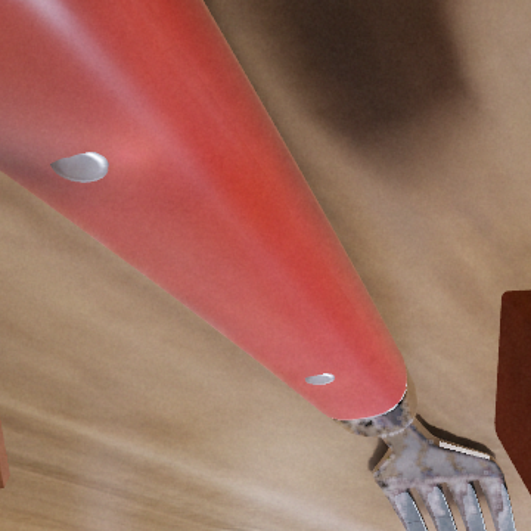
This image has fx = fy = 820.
(1) How far off is the point at column 384, row 149 from the hand's fingertips? Reply in plain English.
Solution: About 1.0 inches from the point at column 384, row 149.
(2) Distance the end effector must still advance to come level with the point at column 11, row 397? Reply in plain English.
Solution: I'd say 1.9 inches.
(3) In the left-right direction, how far is the point at column 11, row 397 from the fingers? Reply in plain English.
Solution: Something like 1.4 inches left.
